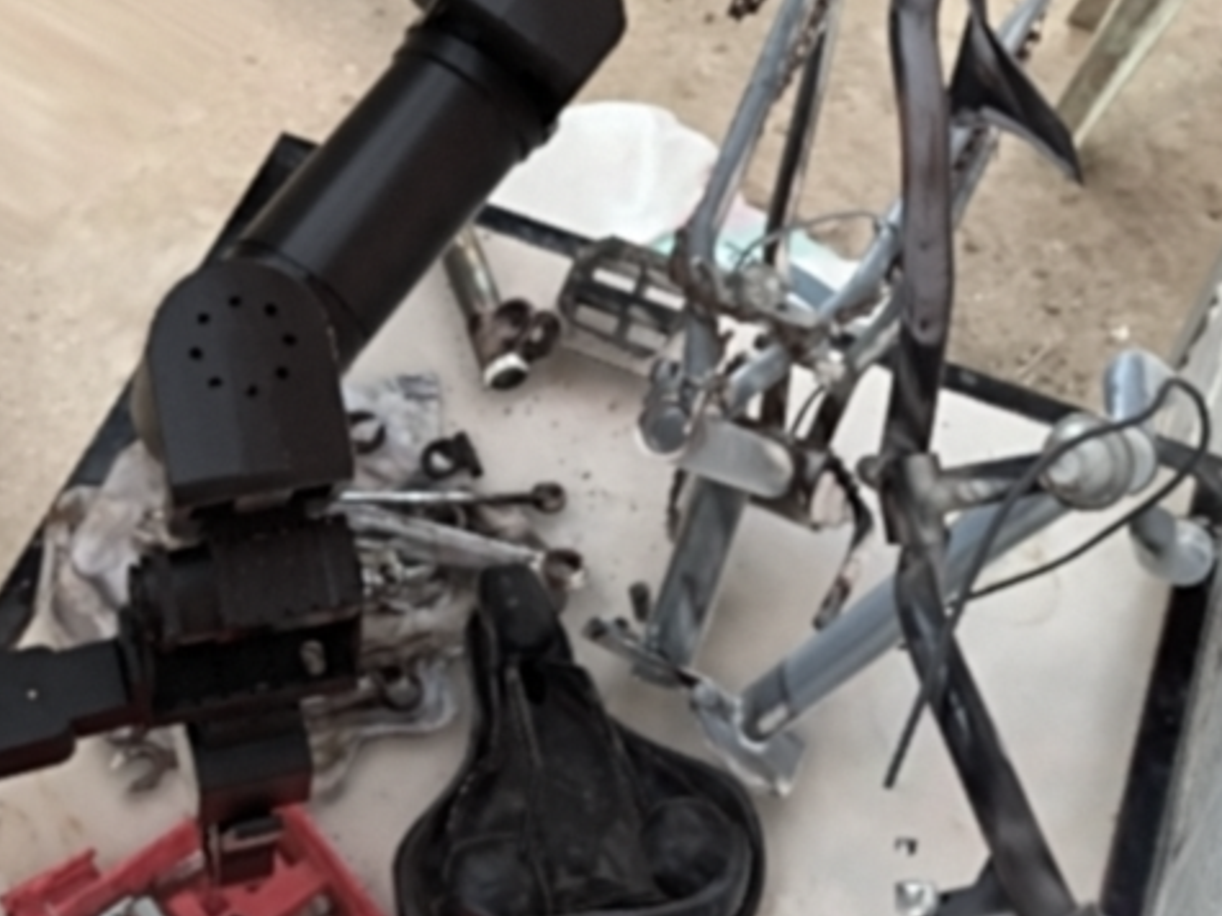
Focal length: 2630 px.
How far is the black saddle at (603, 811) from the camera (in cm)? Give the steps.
True size ~ 17.3 cm
Opposite edges: (458, 769), (766, 860)
Size in the image = sqrt((766 - 458)**2 + (860 - 769)**2) = 321 px
Distance = focal length * true size / size in the image = 2630 * 17.3 / 321 = 141.7 cm
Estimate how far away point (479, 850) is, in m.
1.35
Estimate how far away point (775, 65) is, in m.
1.42
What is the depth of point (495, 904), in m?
1.33
